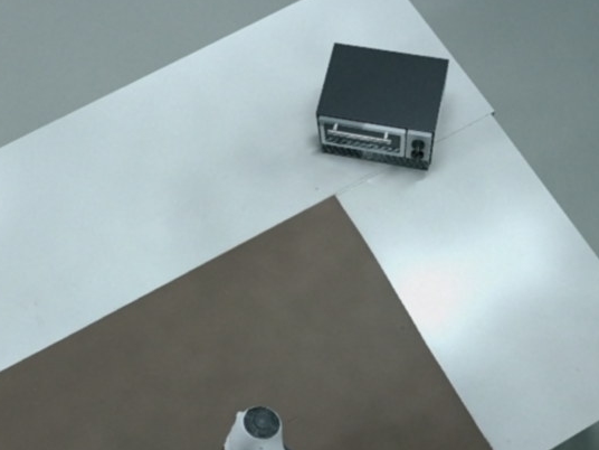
distance camera to the oven seen at (378,116):
6 feet
camera depth of the surface at (178,160):
7 feet
depth offset the surface at (133,56) relative to the surface at (596,358):
4 feet
the oven seen at (378,116) ↔ the surface at (178,160) distance:
2 feet
the surface at (82,200) → the surface at (596,358) length:
4 feet
the surface at (133,56) / the surface at (246,394) distance:
6 feet
the surface at (246,394) z-depth:
6 feet
